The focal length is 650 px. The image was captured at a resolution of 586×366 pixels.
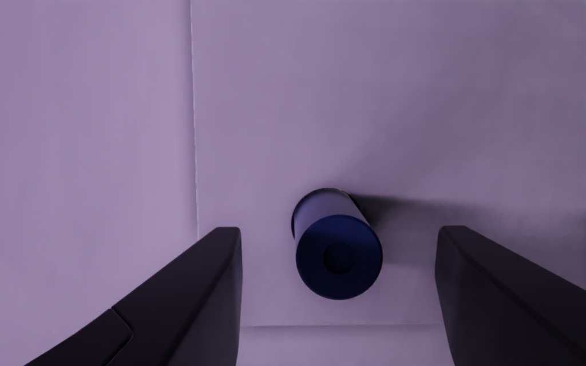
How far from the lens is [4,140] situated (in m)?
0.16

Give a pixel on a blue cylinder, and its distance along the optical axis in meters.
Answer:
[325,247], 0.116 meters

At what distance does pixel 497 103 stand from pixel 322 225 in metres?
0.06

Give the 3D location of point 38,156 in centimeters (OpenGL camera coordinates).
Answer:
(-6.4, 0.7, -16.3)

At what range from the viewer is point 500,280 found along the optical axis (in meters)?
0.08

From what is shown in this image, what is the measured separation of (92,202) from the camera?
6.47 inches

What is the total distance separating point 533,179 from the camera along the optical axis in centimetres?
15.1

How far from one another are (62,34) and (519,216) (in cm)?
11.8

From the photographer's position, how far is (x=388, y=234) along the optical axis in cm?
15.2

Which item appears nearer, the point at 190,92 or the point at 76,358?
the point at 76,358

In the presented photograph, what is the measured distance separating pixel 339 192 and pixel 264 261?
24 millimetres

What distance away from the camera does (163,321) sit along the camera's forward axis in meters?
0.07

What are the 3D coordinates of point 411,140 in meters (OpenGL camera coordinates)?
(0.027, 0.010, -0.150)

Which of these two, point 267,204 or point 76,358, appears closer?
point 76,358

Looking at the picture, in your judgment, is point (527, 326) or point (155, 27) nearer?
point (527, 326)

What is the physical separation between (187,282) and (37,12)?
105 mm

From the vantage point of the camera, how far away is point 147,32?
160 millimetres

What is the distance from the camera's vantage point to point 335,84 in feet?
0.49
